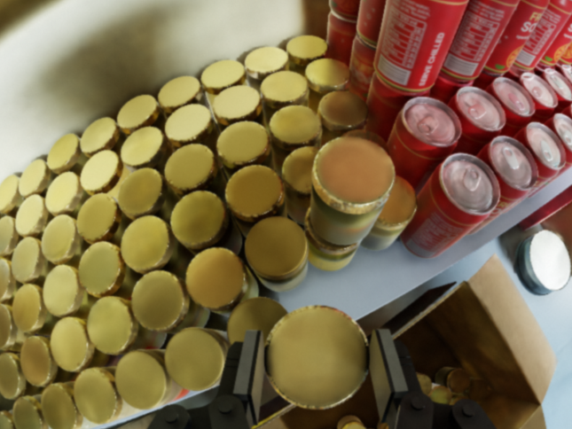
Q: How far is the soda can at x=432, y=231 from where the fingertips are? Round it. Reply in plain English.
A: I estimate 17 cm.
Q: how far left or right do the fingers have to go to be in line with the can at x=406, y=27
Round it. Reply in plain English.
A: About 7 cm to the right.
Q: What up/down adjustment of the end effector, in its own frame, centers it on the can at x=406, y=27? Round it. Reply in plain English.
A: Move 16 cm up.
